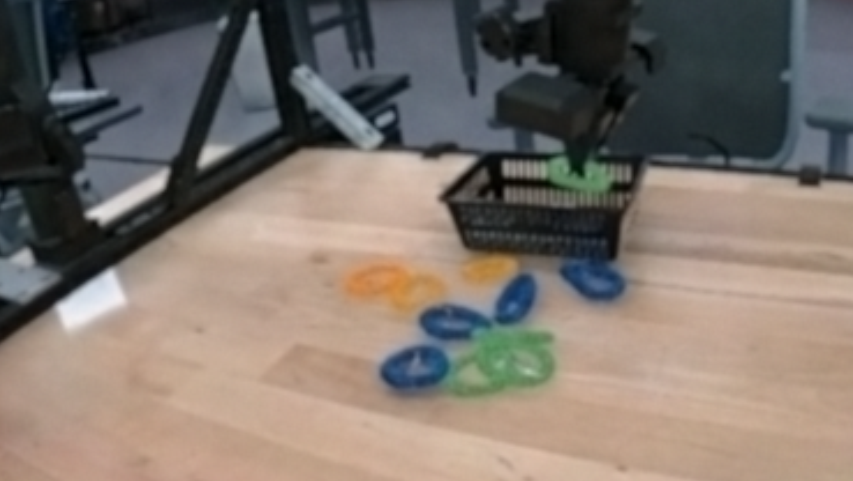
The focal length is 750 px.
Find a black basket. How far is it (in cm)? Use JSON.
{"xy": [518, 232], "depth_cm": 58.4}
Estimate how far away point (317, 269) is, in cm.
63.0
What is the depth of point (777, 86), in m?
1.394
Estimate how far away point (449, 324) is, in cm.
52.7
